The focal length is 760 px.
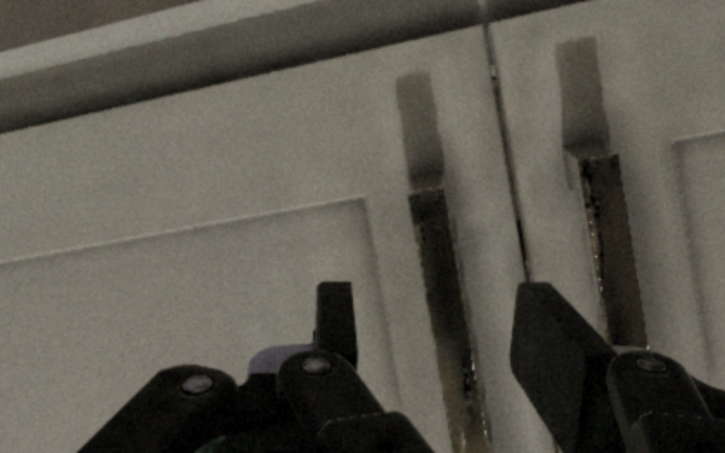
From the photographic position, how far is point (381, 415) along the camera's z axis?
101 millimetres

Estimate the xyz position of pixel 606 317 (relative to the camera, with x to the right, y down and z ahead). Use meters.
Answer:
(0.084, 0.032, 0.278)

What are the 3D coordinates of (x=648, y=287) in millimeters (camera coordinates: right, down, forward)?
(108, 24, 305)

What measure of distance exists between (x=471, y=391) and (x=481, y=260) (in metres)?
0.06

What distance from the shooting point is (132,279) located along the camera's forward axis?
34.0cm

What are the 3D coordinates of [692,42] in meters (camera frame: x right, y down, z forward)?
(0.120, -0.067, 0.296)

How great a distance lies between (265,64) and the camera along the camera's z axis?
1.103 feet

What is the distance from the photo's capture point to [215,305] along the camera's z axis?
336 millimetres

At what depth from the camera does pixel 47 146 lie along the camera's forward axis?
331 millimetres

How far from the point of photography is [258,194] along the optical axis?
1.053 feet

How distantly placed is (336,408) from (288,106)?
0.22 metres

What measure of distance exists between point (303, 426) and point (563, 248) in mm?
218

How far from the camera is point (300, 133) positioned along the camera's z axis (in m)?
0.32

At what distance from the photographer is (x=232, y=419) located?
11.6 centimetres

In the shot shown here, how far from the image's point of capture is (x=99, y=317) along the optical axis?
13.52 inches
